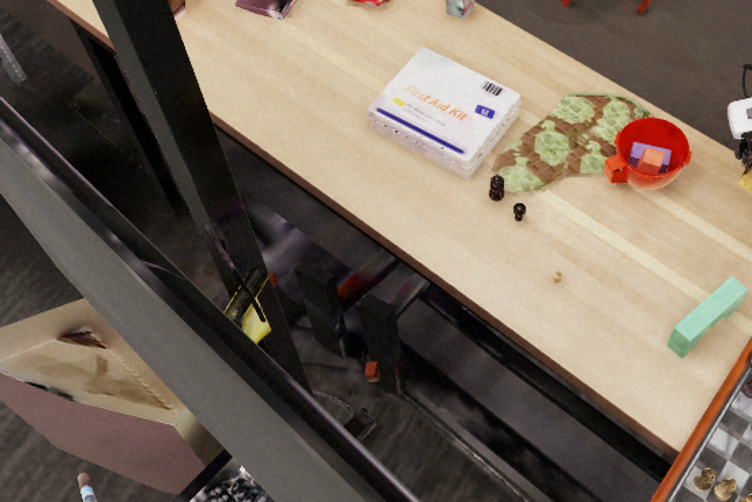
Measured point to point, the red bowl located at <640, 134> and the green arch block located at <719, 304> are 0.4 metres apart.
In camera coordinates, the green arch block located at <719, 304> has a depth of 1.6 metres.
